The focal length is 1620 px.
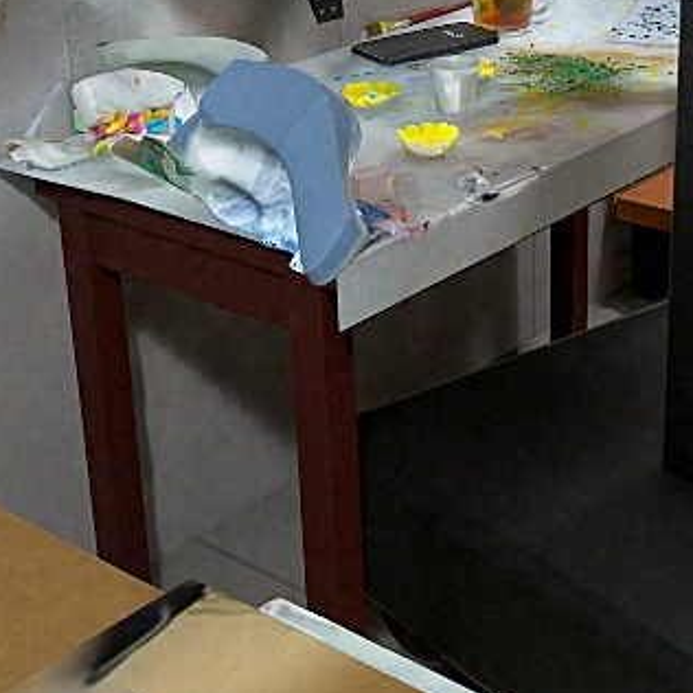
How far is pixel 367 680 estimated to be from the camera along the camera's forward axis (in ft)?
3.581

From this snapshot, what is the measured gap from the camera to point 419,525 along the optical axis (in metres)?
1.520

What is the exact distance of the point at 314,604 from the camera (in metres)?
1.518

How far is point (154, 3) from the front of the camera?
1675 mm

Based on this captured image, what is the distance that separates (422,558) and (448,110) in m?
0.453

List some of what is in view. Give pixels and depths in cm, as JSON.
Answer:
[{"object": "black phone", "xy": [413, 49], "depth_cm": 184.8}]

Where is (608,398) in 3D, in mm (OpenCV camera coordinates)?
(270, 53, 1668)

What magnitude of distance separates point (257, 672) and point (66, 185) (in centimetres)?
60.8

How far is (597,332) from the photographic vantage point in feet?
5.941

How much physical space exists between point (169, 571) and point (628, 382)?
1.882 feet

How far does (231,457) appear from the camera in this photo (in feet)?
6.420

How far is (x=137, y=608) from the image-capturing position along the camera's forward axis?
122.1 cm

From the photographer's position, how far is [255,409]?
6.452 feet

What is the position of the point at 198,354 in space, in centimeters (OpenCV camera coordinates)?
(-16.9, 0.8, 186.7)
